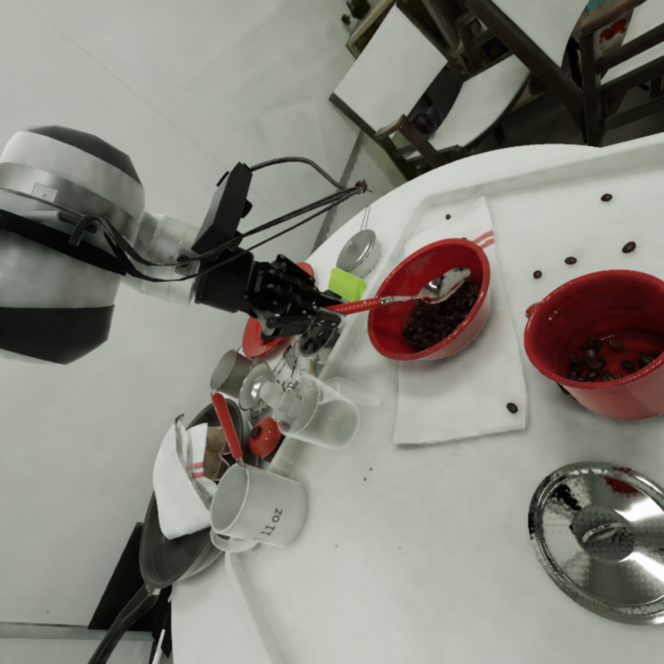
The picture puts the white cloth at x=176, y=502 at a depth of 24.7 inches.
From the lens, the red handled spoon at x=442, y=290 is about 16.8 inches away.
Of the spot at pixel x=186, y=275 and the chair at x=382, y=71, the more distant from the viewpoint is the chair at x=382, y=71.
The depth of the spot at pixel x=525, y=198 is 18.0 inches.
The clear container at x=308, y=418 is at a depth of 19.5 inches.
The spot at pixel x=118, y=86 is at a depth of 37.6 inches.
